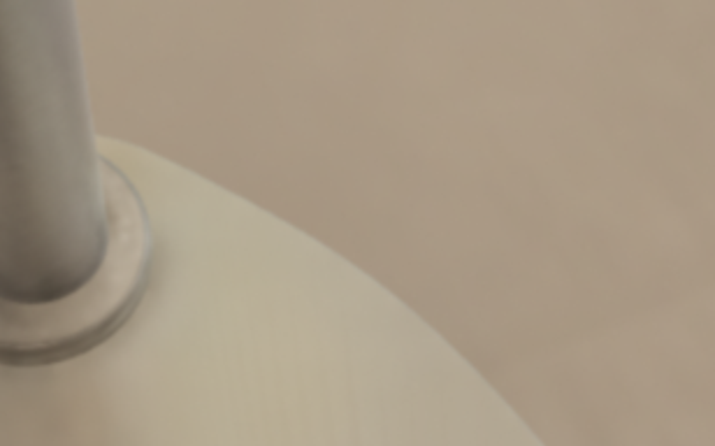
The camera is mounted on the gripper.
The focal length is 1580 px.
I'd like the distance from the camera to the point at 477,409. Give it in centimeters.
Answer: 26.0
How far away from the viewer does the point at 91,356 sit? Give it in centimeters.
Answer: 25.9
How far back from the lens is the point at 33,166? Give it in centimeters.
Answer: 22.0
